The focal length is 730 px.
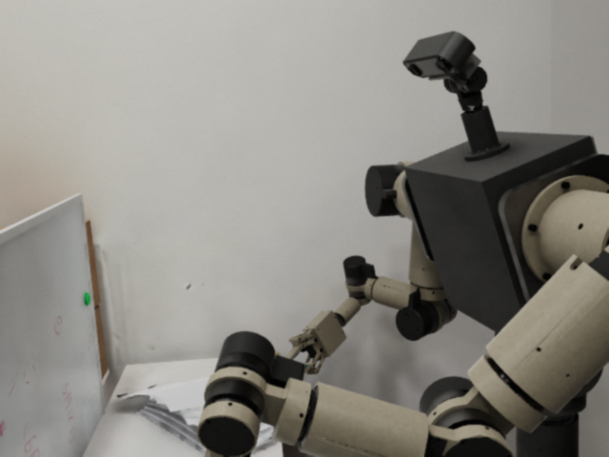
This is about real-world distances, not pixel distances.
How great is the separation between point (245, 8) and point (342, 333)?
2.807 feet

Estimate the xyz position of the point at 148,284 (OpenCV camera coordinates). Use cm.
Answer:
(-41.9, 15.0, 197.8)

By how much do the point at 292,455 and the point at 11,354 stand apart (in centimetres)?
115.5

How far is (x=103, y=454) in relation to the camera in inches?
57.96

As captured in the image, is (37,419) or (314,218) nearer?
(37,419)

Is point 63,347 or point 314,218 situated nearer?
point 63,347

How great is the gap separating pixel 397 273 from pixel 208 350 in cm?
56.0

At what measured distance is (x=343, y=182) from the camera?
1965 mm

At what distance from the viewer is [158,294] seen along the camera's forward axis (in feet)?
6.51

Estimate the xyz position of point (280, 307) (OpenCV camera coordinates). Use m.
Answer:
(-0.067, 0.215, 2.013)

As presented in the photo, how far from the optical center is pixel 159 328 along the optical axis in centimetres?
200.1

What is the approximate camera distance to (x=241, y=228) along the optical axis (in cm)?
196.8

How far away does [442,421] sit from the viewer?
2.528 ft

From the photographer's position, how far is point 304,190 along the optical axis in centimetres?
196.2

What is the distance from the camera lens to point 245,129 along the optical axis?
1923 millimetres

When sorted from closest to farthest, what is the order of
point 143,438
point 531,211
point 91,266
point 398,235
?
1. point 531,211
2. point 143,438
3. point 91,266
4. point 398,235

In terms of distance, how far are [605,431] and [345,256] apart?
93.6 centimetres

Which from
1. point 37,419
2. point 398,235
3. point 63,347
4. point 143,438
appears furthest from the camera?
point 398,235

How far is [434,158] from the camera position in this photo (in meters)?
1.24

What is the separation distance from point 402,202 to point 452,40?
45.8 cm

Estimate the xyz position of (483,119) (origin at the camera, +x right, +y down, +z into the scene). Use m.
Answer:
(0.269, -0.163, 1.102)

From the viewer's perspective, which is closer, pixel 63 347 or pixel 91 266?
pixel 63 347

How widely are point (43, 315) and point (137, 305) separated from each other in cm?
70.9
